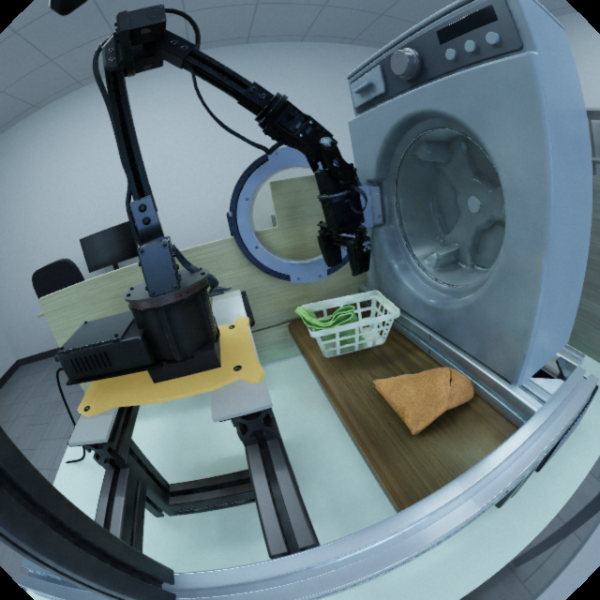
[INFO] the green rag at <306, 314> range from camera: 408 mm
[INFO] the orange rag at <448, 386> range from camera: 277 mm
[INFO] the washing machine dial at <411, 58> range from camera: 234 mm
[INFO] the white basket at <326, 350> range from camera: 422 mm
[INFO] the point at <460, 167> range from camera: 347 mm
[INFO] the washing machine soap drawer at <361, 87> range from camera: 352 mm
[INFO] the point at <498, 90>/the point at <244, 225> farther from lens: the point at <244, 225>
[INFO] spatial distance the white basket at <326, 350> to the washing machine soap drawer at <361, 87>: 436 mm
